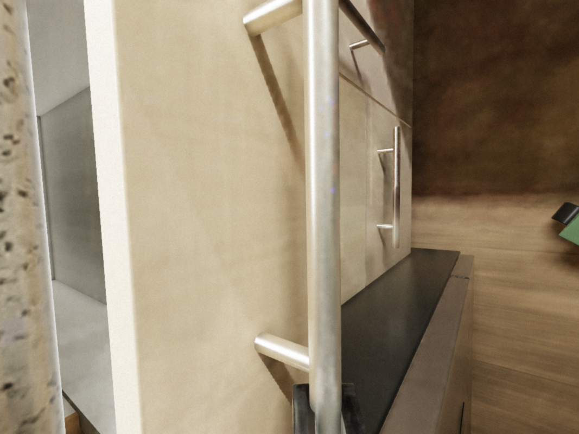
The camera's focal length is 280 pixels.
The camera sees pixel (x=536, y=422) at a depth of 0.681 m.
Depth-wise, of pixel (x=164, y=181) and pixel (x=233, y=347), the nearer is pixel (x=164, y=181).
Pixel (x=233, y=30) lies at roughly 0.105 m from the camera.
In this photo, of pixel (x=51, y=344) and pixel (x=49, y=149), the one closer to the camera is pixel (x=51, y=344).
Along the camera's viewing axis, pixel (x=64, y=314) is 0.301 m out.
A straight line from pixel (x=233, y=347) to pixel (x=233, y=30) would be 0.121 m long.
